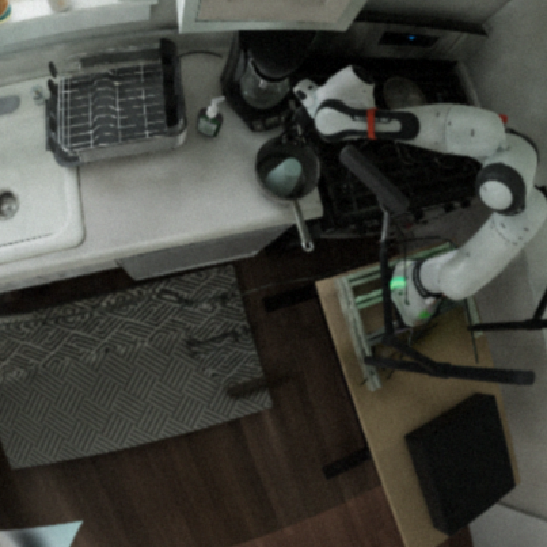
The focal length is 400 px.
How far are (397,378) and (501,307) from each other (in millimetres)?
750

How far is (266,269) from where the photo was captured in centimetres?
210.3

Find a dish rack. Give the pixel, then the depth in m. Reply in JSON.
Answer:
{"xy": [137, 56], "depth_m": 1.053}

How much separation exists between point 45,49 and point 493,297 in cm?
203.9

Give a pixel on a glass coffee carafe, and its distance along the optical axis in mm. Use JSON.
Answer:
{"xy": [266, 91], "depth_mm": 1059}

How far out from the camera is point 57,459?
5.590 ft

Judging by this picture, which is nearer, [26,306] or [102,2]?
[102,2]

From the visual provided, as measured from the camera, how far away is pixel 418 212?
138.3 centimetres

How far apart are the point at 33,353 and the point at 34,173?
38.90 inches

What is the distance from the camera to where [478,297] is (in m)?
1.777

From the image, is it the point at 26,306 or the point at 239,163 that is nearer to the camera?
the point at 239,163

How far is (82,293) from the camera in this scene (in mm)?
1850

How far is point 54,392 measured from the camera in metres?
1.750

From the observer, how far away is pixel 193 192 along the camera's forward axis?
44.61 inches

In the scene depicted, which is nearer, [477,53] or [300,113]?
[300,113]

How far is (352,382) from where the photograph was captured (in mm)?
1243

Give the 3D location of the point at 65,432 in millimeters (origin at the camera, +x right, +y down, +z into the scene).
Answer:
(-1054, 798, 1737)

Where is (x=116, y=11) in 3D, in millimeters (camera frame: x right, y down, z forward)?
(-476, -696, 898)

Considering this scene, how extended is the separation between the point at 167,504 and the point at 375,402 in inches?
51.53

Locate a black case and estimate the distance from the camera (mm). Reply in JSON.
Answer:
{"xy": [455, 494], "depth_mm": 1164}
